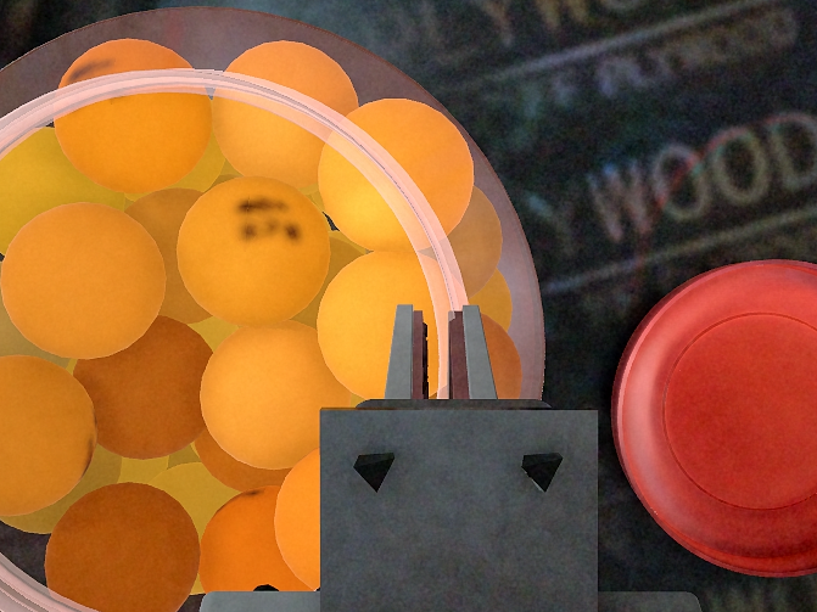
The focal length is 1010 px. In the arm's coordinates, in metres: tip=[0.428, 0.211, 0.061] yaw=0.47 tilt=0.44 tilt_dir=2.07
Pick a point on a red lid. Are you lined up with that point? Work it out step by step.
Red lid: pixel (710, 450)
Where the gripper would land: (437, 339)
Gap right in the picture ≈ 0.115 m
Gap up in the picture ≈ -0.059 m
Picture right, in the arm's axes = (cos(yaw), sin(yaw)) = (cos(0.47), sin(0.47)) = (0.892, 0.453)
Picture up, in the arm's axes = (-sin(yaw), cos(yaw)) = (-0.453, 0.892)
Move = gap right × picture right + gap up × picture up = 0.115 × (0.892, 0.453) + (-0.059) × (-0.453, 0.892) = (0.129, -0.001) m
Goal = tip + move = (0.428, 0.211) + (0.129, -0.001) = (0.557, 0.210) m
Distance to move = √(0.129² + (-0.001)²) = 0.129 m
Lined up (within 0.02 m)? 0.129 ≥ 0.02, so no
